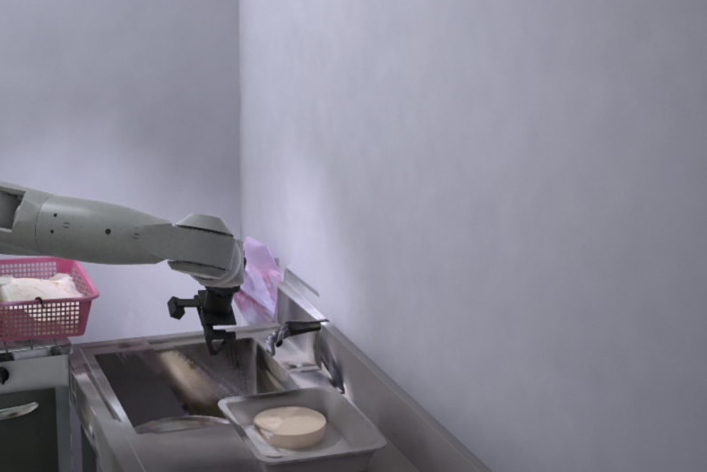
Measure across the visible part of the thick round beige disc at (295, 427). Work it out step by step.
Real size ≈ 14.6 cm
Endpoints: (254, 427), (325, 427)
Apparent size = 325 - 254 = 71 px
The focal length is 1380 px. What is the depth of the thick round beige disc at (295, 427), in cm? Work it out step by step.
Depth = focal length × real size / apparent size = 1380 × 14.6 / 71 = 283.8 cm
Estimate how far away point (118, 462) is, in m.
2.795
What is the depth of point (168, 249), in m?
2.385
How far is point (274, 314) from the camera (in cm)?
363.0
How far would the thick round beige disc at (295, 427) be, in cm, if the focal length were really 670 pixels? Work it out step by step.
Depth = focal length × real size / apparent size = 670 × 14.6 / 71 = 137.8 cm
